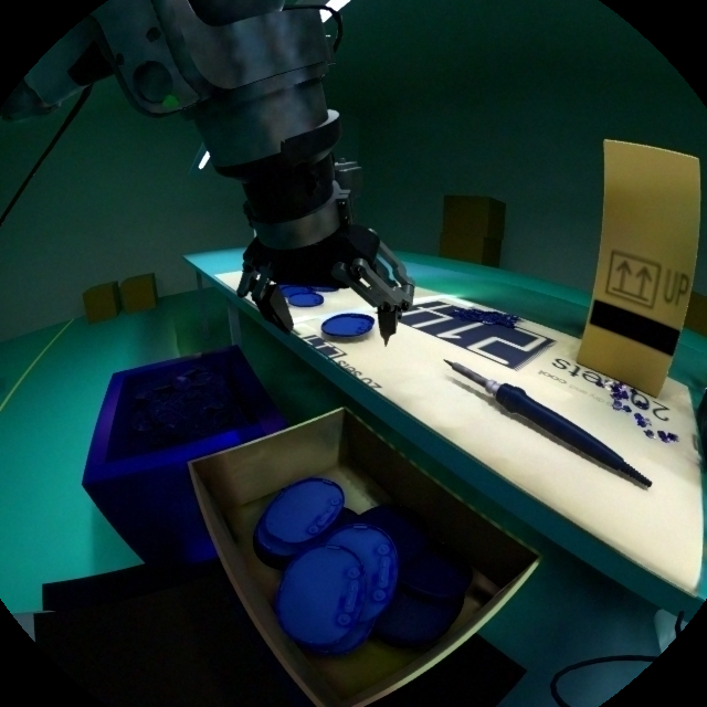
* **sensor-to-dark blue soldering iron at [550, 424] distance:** 18.3 cm.
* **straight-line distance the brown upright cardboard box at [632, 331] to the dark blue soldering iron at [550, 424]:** 19.5 cm.
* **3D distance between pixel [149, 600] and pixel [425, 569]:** 39.4 cm.
